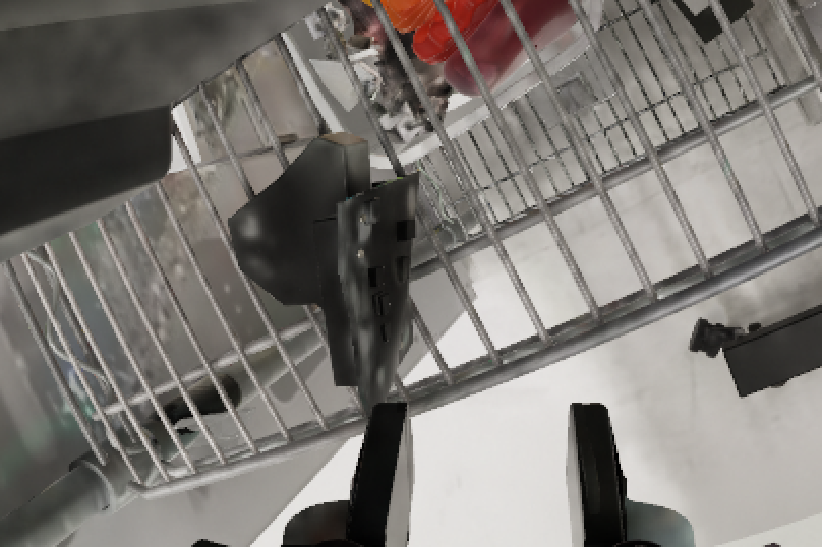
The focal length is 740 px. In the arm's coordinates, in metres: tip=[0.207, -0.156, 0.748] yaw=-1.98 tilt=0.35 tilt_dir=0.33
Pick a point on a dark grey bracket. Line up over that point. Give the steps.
Dark grey bracket: pixel (316, 202)
Spot straight below the gripper: (646, 130)
Gap right in the picture: about -0.080 m
Gap up in the picture: about 0.034 m, ignoring height (the point only appears below the landing spot because of the viewpoint)
Picture right, in the arm's axes = (cos(yaw), sin(yaw)) = (cos(-1.98), sin(-1.98)) = (-0.398, -0.917)
Picture up, in the arm's axes = (-sin(yaw), cos(yaw)) = (0.917, -0.398)
Move = gap right * picture right + gap up * picture up = -0.080 * (-0.398, -0.917) + 0.034 * (0.917, -0.398) = (0.063, 0.060) m
Goal = tip + move = (0.207, -0.156) + (0.063, 0.060) = (0.270, -0.096) m
Length of the move = sqrt(0.063^2 + 0.060^2) = 0.087 m
Lined up before the move (within 0.02 m)? 0.087 >= 0.02, so no
